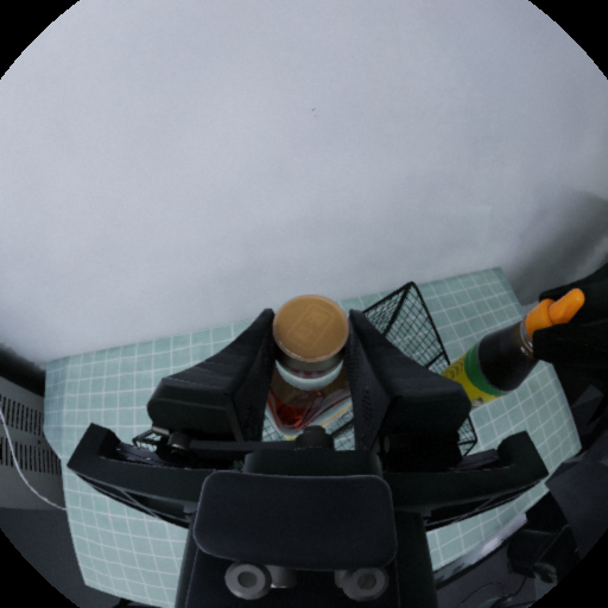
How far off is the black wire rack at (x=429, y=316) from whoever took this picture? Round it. 29 cm
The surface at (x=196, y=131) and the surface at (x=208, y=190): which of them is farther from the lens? the surface at (x=208, y=190)
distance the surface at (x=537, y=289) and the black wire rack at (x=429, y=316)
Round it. 120 cm
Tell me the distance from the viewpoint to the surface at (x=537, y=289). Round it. 92 cm
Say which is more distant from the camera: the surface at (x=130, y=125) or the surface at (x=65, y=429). the surface at (x=65, y=429)
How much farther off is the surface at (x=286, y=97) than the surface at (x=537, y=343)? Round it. 10 cm
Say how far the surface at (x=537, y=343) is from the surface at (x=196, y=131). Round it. 34 cm
